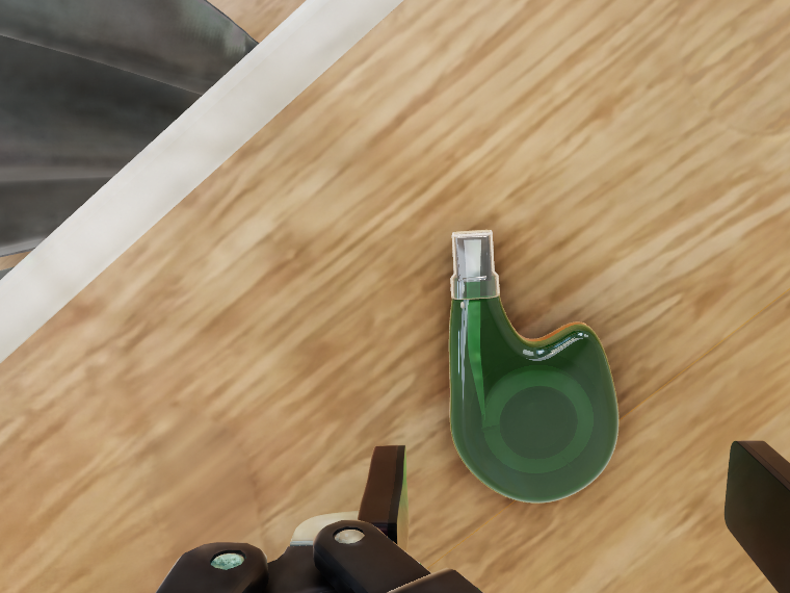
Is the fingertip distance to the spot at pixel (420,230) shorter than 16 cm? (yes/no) Yes.
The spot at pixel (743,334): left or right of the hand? Right.
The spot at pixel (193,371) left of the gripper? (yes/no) Yes.
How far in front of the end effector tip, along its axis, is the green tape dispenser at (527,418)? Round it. About 4 cm.
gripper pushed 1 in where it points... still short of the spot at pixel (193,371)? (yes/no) Yes.
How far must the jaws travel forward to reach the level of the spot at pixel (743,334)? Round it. About 5 cm.
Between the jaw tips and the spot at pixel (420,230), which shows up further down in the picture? The jaw tips.
